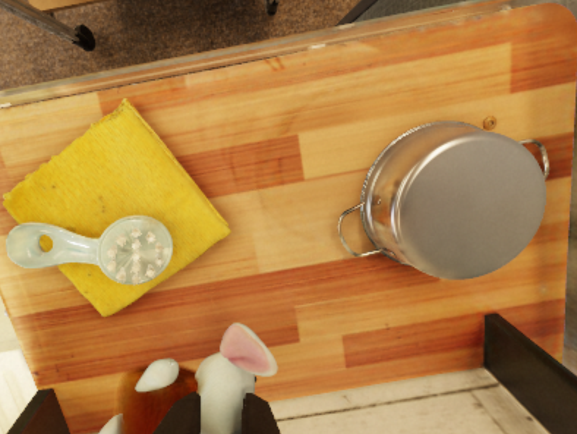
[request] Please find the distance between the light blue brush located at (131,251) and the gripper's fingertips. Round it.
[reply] 9 cm in a straight line.
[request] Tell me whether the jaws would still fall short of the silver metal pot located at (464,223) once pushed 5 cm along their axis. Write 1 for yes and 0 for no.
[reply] 0
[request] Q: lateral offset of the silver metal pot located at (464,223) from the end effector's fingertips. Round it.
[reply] That's 13 cm right.
